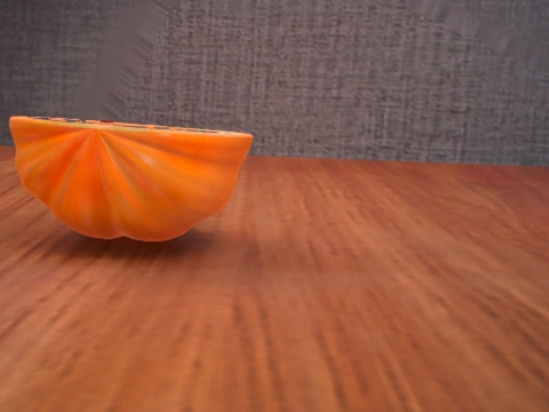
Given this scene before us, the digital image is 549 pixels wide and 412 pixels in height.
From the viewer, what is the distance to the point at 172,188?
17.9cm

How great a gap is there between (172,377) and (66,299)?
0.143 ft

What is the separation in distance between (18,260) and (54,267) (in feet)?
0.035

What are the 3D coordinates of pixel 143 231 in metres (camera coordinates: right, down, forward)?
(-0.032, 0.006, 0.187)

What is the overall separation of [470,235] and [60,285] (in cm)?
12.3

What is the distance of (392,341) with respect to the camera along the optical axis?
0.463 feet

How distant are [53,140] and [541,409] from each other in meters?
0.120

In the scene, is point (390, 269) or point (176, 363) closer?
point (176, 363)

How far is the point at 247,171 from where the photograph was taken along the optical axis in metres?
0.332

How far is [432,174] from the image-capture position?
0.345 meters

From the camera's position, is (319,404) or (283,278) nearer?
(319,404)

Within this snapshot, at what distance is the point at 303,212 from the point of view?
25.1cm

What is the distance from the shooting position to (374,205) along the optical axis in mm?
268

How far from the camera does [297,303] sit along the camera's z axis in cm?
16.0

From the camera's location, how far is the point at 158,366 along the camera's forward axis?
0.125 meters

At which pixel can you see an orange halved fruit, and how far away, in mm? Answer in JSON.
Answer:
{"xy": [77, 184], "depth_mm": 180}

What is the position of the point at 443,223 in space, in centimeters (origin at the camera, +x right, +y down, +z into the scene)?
(5.3, 0.6, 24.4)

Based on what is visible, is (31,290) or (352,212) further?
(352,212)
